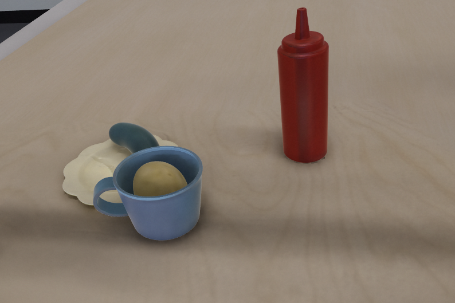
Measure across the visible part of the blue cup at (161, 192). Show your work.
Physical span ≈ 6.8 cm
Edges: (94, 188), (201, 195)
Span in the image = √((201 − 94)² + (195 − 188)²) = 107 px
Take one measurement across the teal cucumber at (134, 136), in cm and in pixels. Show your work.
Physical span ≈ 2.1 cm
Edges: (127, 148), (141, 126)
Span in the image = √((141 − 127)² + (148 − 126)²) = 26 px
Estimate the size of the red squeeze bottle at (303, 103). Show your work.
Physical span ≈ 11.1 cm
Edges: (303, 7), (303, 162)
Span in the image = 162 − 7 = 155 px
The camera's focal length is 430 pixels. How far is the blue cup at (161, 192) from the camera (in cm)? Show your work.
Depth = focal length × physical span / span in the image = 430 × 6.8 / 107 = 27.3 cm
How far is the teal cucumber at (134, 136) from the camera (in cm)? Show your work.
Depth = focal length × physical span / span in the image = 430 × 2.1 / 26 = 34.7 cm
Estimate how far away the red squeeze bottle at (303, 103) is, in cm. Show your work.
Depth = focal length × physical span / span in the image = 430 × 11.1 / 155 = 30.8 cm
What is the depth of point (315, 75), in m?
0.29
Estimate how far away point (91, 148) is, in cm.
37.4
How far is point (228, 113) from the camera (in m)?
0.41
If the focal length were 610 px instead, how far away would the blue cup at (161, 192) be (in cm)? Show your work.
Depth = focal length × physical span / span in the image = 610 × 6.8 / 107 = 38.8 cm
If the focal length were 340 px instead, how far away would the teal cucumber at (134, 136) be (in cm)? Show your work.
Depth = focal length × physical span / span in the image = 340 × 2.1 / 26 = 27.5 cm
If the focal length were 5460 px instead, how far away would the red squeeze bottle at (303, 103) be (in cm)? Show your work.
Depth = focal length × physical span / span in the image = 5460 × 11.1 / 155 = 391.0 cm
